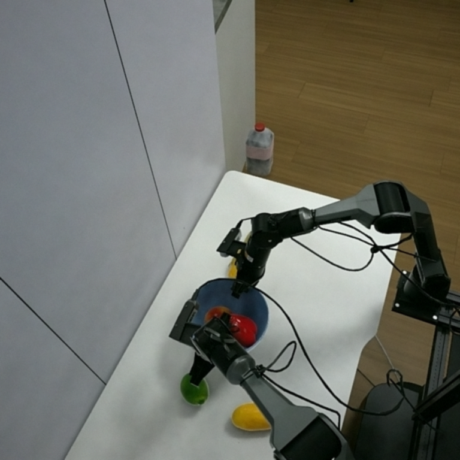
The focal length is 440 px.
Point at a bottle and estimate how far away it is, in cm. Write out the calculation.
Position in the image: (260, 135)
Edges: (245, 149), (272, 149)
Size in pixels = 272 − 245 = 27 px
Physical size ≈ 15.1 cm
Depth = focal length × physical size / size in pixels = 440 × 15.1 / 27 = 246.1 cm
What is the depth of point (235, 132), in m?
2.163
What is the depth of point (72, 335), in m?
0.898
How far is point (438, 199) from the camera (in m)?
2.331
